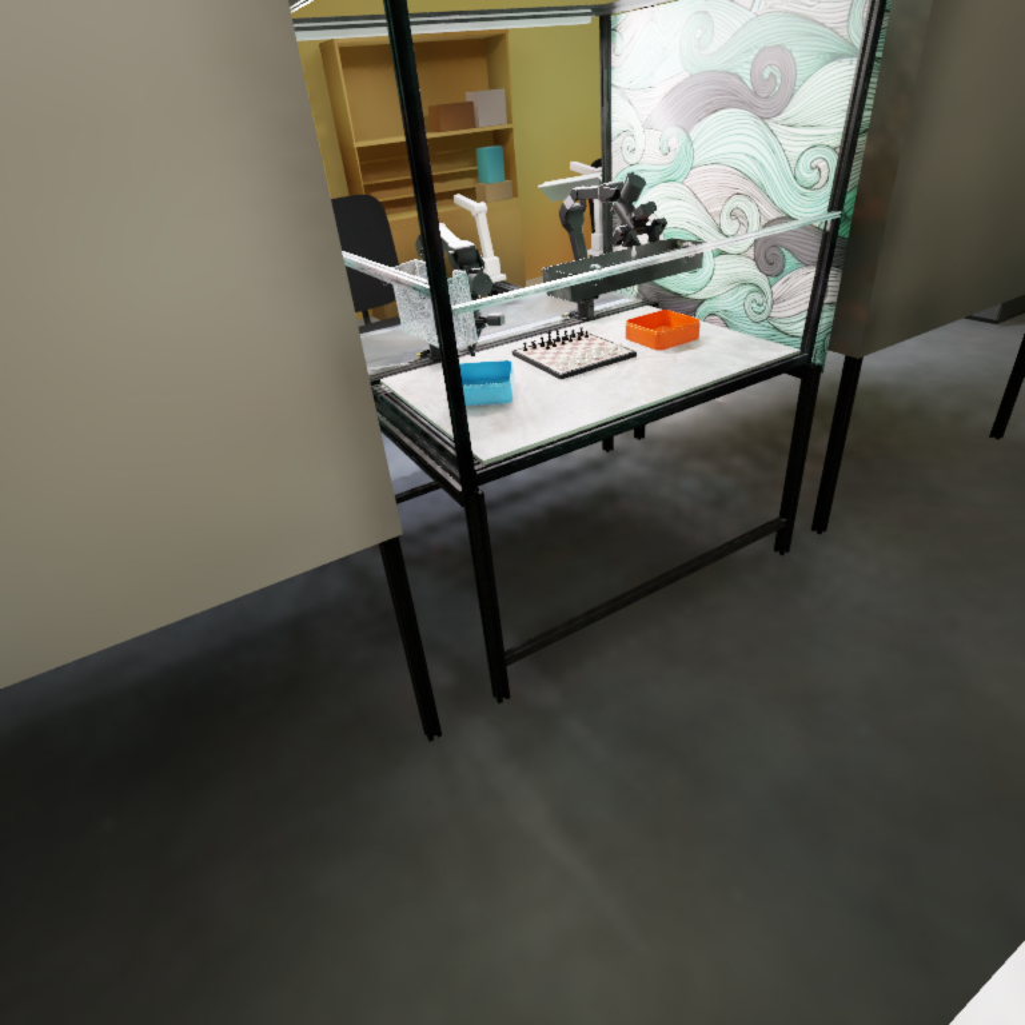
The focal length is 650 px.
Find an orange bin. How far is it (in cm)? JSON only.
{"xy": [662, 323], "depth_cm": 226.3}
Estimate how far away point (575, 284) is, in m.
1.459
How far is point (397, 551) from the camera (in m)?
1.472
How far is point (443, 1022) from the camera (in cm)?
125.5
